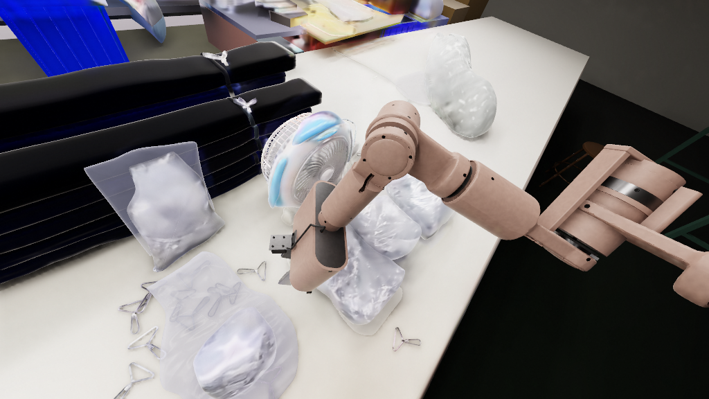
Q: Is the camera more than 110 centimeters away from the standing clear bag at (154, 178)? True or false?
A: false
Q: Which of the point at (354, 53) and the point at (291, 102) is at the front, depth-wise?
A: the point at (291, 102)
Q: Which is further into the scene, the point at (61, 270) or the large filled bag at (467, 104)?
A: the large filled bag at (467, 104)
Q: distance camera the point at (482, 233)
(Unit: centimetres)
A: 77.8 centimeters
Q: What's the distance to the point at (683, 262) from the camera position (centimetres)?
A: 22.5 centimeters
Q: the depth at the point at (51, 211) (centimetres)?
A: 41.2 centimeters
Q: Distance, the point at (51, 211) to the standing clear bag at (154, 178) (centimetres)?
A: 16.4 centimeters
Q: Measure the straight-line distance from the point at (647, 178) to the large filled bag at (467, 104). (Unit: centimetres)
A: 94.0 centimeters
